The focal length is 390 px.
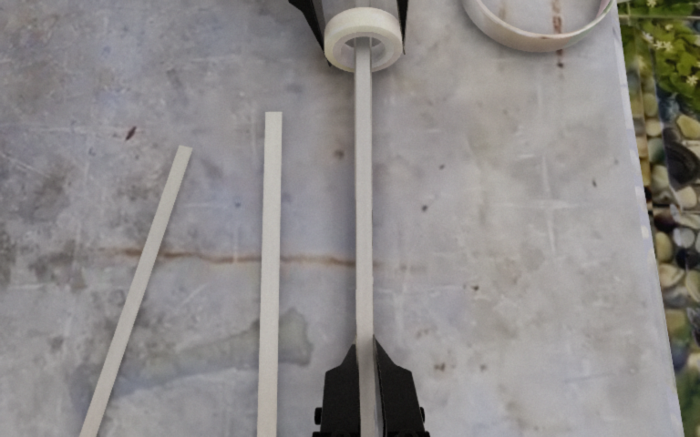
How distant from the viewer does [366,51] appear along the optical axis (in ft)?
0.65

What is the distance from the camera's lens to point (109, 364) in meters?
0.19

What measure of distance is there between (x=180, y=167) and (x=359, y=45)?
0.372ft

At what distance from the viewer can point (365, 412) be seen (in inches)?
6.39

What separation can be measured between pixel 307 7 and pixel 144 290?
163 millimetres

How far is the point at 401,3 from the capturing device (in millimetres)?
185

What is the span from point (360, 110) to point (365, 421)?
141 millimetres

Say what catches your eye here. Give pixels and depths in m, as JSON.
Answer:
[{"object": "white tape roll", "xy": [390, 30], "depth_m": 0.187}, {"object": "off-white strip", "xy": [363, 234], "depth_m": 0.178}, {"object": "thin white ring", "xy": [539, 43], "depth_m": 0.216}]

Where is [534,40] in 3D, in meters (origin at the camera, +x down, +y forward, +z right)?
(-0.098, 0.214, 0.102)

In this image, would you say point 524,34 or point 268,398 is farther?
point 524,34

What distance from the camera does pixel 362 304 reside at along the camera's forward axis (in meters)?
0.17

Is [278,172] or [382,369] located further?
[278,172]

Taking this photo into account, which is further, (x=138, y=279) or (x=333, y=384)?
(x=138, y=279)

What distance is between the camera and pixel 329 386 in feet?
0.42

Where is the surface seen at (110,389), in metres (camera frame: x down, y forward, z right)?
(0.082, 0.187, -0.115)

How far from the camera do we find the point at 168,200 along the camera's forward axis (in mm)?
205

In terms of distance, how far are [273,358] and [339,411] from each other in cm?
8.1

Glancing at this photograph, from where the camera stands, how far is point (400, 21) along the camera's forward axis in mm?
192
